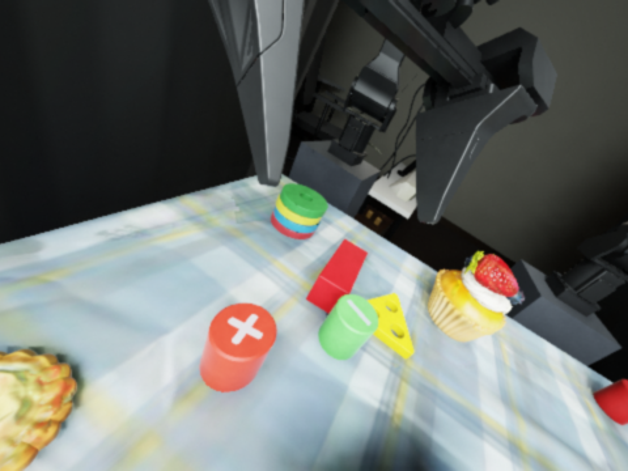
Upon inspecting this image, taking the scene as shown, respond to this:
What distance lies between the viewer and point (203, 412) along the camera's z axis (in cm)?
11.1

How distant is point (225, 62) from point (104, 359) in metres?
0.74

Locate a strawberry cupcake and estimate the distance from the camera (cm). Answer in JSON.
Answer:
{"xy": [474, 314], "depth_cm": 17.0}

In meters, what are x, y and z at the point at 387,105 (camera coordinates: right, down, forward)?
(0.133, -0.219, 0.391)

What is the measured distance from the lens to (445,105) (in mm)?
134

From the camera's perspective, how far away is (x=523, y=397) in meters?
0.17

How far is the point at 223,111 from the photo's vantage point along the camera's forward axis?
29.86 inches

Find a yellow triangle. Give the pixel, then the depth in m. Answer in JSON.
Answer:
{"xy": [385, 317], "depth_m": 0.176}

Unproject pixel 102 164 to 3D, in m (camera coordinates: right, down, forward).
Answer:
(-0.394, -0.139, 0.545)

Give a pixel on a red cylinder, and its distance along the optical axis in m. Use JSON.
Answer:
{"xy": [238, 334], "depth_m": 0.109}

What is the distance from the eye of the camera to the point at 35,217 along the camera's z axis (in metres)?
0.49

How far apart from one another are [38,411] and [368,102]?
465 mm

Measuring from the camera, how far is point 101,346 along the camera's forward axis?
0.394ft

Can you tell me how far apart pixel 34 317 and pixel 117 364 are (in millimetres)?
39

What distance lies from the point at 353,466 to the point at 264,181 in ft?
0.43

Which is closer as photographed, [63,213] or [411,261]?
[411,261]

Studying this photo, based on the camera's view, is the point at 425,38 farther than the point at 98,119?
No

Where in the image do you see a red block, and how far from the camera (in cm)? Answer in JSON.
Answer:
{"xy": [340, 276], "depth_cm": 16.6}

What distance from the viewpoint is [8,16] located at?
1.157 ft

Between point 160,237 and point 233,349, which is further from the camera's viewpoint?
point 160,237

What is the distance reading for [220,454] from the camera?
0.10 metres

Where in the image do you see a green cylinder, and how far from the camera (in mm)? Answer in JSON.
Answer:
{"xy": [342, 321], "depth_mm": 133}
